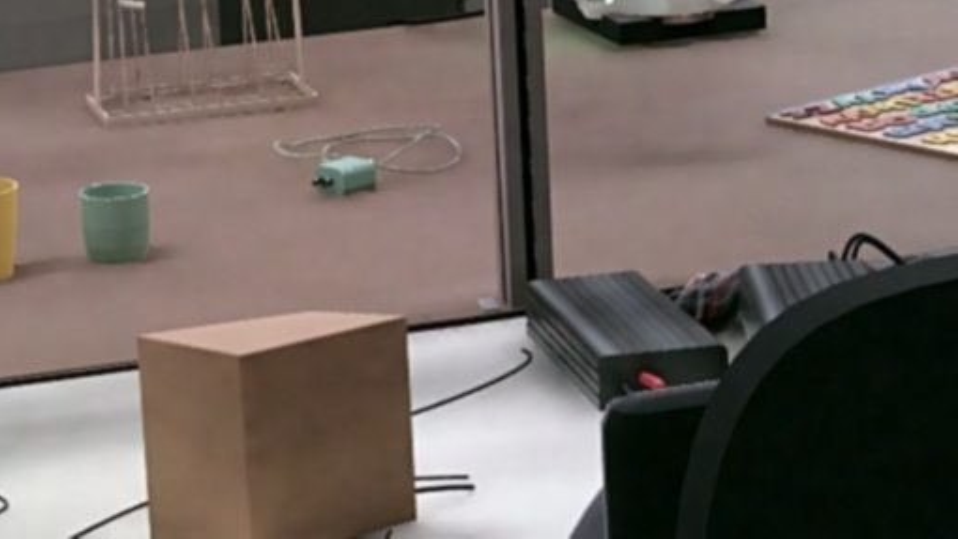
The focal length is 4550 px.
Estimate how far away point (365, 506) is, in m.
3.34
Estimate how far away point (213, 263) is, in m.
4.12
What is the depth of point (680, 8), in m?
4.90
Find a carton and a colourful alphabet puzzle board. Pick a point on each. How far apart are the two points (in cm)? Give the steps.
Carton: at (305, 419), depth: about 330.1 cm
Colourful alphabet puzzle board: at (925, 111), depth: about 448.5 cm
Offset in the image plane: about 66.5 cm
Depth offset = 448.5 - 330.1 = 118.4 cm
Straight-line distance = sqrt(offset in the image plane^2 + depth offset^2) = sqrt(66.5^2 + 118.4^2) = 135.8 cm
